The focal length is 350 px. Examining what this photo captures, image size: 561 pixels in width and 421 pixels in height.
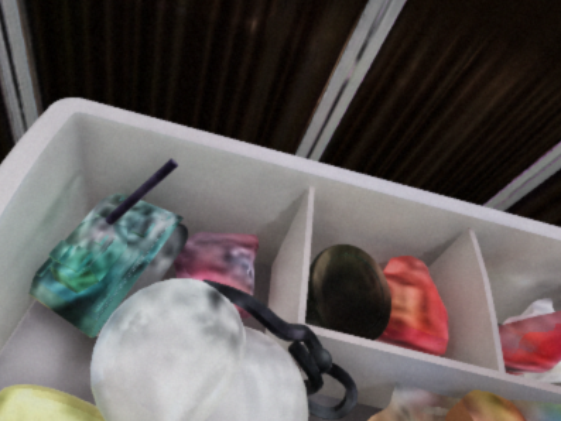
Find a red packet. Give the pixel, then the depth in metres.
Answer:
(544, 351), 0.113 metres

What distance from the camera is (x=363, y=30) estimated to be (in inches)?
20.38

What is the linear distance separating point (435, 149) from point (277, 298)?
70.7 centimetres

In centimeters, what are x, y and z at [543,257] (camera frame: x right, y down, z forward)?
(9.4, 1.7, 14.0)

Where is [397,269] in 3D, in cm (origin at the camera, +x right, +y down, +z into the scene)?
(4.3, 2.2, 13.8)

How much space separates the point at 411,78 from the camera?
1.978 ft

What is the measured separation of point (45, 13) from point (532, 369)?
0.550 meters

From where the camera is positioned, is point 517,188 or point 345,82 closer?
point 345,82

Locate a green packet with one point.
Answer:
[153, 236]

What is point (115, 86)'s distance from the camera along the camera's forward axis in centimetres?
49.6

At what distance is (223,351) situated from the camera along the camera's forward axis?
0.070m

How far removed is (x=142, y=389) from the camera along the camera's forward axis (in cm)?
6.2

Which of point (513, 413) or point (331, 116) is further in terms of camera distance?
point (331, 116)

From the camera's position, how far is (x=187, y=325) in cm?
6.8

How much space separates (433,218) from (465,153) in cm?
71.9

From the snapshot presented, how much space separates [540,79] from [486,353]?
0.691 m

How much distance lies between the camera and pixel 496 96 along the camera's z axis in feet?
2.138

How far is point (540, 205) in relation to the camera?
33.92 inches

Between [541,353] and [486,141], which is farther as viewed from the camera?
[486,141]
